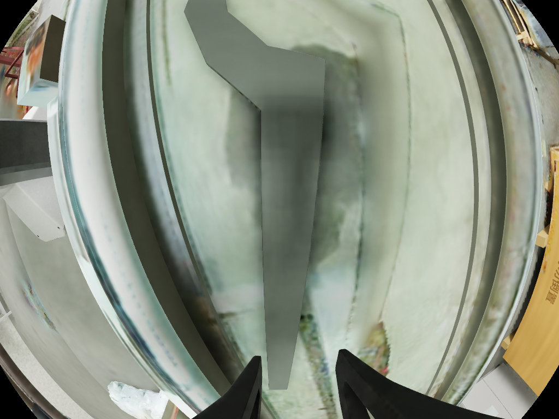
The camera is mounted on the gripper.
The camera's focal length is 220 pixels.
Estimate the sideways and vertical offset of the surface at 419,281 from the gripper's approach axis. To line the gripper up with the surface at 419,281 in its own frame, it should move 8.7 cm right and 1.2 cm up.
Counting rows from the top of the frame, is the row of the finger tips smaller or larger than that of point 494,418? The row number is smaller for the finger tips.
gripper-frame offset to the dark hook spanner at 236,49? You'd move 3.0 cm left, 14.4 cm up and 2.6 cm forward.
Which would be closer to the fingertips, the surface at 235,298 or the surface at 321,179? Should be the surface at 235,298.
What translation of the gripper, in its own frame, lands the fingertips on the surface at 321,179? In the end effector's own frame, reaching the surface at 321,179 takes a move of 1.2 cm right, 7.8 cm up and 3.9 cm forward.
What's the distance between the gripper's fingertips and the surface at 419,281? I'd put it at 10.0 cm.
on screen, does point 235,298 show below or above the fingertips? Point 235,298 appears above the fingertips in the image.
